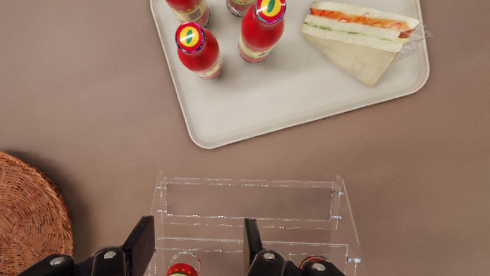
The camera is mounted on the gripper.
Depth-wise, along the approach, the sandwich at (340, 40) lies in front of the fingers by 9 inches.
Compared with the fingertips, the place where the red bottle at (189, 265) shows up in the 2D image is lower.
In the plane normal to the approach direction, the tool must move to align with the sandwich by 7 inches to the right and 6 inches up.
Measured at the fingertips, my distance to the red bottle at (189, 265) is 10 inches.
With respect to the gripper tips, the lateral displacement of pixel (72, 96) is 9 inches to the left.
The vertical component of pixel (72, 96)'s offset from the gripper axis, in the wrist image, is 3 inches up.
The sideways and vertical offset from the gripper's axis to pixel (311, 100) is 6 inches to the right and 3 inches up.
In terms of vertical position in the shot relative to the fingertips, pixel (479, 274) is further down.
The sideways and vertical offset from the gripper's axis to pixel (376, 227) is 11 inches to the right and 5 inches down.
